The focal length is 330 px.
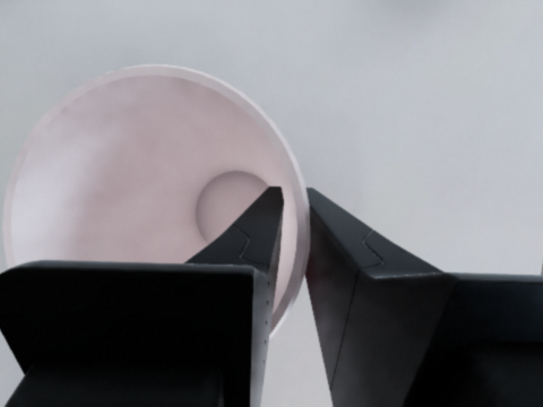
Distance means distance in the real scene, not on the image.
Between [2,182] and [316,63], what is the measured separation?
0.844ft

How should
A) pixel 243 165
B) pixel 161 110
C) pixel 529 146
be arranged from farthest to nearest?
1. pixel 529 146
2. pixel 243 165
3. pixel 161 110

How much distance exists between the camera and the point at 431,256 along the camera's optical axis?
22.3cm

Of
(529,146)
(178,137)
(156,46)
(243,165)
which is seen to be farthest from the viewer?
(156,46)

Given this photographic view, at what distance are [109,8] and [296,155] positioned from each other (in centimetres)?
18.5

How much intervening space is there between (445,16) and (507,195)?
5.01 inches

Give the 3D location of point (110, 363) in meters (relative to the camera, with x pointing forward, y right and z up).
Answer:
(0.040, -0.020, -0.020)

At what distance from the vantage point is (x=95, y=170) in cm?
12.6

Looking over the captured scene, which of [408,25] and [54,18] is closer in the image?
[408,25]

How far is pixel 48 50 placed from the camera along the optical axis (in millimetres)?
255

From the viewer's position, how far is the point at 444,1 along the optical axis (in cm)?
22.8

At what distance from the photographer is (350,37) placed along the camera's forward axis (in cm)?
23.3

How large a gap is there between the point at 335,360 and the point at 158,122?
103 millimetres

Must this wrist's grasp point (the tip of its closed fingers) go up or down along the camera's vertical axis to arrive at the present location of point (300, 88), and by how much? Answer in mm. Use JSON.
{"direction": "up", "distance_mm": 81}

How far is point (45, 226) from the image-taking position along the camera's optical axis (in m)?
0.111

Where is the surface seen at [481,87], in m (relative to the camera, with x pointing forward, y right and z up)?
(0.224, 0.140, 0.077)

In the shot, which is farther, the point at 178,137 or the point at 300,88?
the point at 300,88

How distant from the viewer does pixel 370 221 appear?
0.227m

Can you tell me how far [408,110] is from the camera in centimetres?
22.8

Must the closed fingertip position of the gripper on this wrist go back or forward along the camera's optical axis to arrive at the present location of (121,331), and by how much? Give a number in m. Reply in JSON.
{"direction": "back", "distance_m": 0.072}

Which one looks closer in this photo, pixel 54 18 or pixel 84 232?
pixel 84 232

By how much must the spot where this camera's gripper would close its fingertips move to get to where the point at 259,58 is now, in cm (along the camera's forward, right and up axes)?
(12.9, -1.4, 10.5)

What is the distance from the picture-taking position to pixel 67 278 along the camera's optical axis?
3.3cm

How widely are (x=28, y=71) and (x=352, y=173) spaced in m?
0.262

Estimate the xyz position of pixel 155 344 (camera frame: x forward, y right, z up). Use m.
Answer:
(0.039, -0.014, -0.017)

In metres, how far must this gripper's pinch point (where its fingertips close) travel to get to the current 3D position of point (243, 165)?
0.085

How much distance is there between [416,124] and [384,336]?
208 mm
